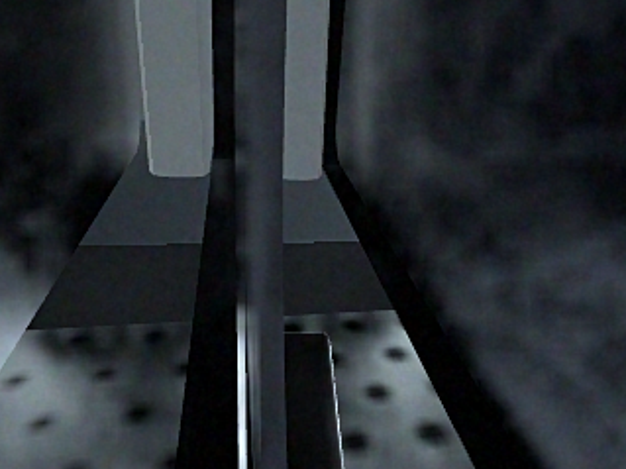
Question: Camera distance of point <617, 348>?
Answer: Roughly 3.0cm

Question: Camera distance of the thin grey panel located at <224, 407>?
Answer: Roughly 4.8cm

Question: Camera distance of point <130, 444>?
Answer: Roughly 6.5cm

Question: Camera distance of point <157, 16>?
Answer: Roughly 9.9cm

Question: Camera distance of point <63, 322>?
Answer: Roughly 8.4cm

